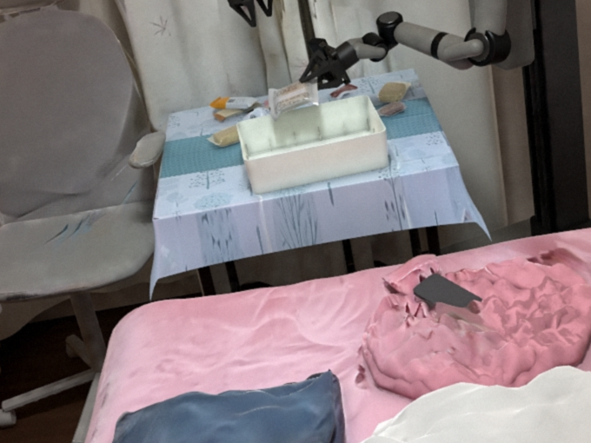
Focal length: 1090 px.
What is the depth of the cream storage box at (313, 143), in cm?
259.3
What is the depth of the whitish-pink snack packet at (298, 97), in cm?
266.0
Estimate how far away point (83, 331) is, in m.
2.955
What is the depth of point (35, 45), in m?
2.932
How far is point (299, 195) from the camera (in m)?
2.399
